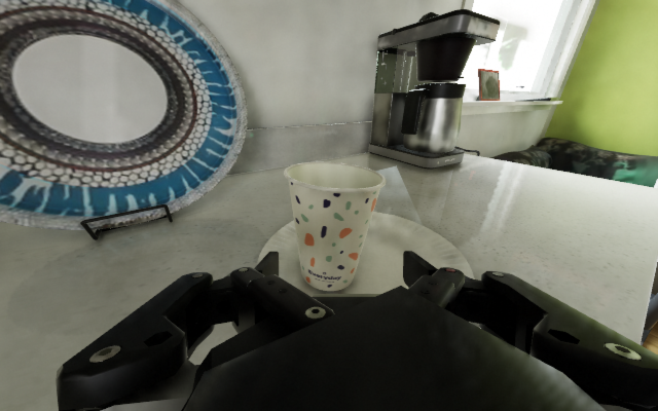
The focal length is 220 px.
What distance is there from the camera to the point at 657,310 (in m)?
1.065

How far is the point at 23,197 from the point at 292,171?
377mm

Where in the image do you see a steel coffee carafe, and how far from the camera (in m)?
(424, 104), 0.589 m

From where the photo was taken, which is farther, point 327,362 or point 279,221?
point 279,221

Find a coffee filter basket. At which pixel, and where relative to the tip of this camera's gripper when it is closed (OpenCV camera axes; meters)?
(443,63), offset (0.270, -0.387, 0.369)

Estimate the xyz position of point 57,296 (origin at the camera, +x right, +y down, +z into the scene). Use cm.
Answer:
(-26.8, 9.0, 21.6)

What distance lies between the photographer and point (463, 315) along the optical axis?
0.100m

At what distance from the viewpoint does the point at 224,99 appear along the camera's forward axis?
1.416 ft

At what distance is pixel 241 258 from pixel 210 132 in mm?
273

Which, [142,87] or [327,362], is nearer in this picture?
[327,362]

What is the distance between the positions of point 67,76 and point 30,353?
373 millimetres

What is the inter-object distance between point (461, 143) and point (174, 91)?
49.96 inches

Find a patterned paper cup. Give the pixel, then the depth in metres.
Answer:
[337, 197], 0.160 metres

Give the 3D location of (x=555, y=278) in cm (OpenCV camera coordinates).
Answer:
(24.5, 8.0, 23.7)

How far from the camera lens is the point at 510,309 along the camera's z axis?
9.5cm

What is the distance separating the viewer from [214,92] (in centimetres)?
42.3

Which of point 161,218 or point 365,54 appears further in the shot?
point 365,54

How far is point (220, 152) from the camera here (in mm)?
416

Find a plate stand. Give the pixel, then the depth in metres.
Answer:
(87, 229), 0.284 metres

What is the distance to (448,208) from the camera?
39.3cm

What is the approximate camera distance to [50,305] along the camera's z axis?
0.206 m
